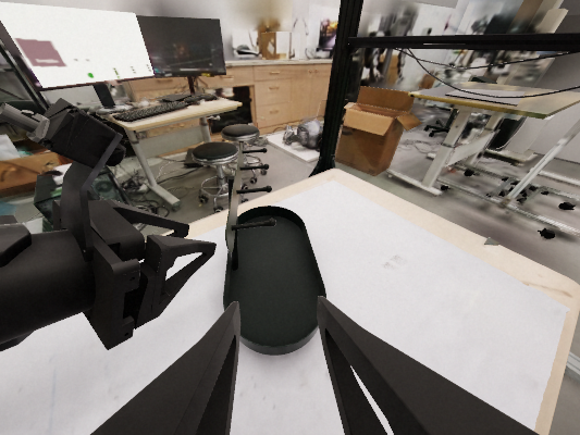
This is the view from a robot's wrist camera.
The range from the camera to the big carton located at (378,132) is 68.9 in.
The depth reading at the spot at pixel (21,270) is 3.7 in.
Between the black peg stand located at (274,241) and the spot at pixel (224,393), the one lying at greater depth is the black peg stand located at (274,241).
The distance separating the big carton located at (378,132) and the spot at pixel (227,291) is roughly 72.2 in.
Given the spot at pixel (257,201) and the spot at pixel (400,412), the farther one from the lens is the spot at pixel (257,201).
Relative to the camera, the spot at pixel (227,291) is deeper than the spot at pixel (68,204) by 8.3 in.
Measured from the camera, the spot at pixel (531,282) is 16.5 in away.
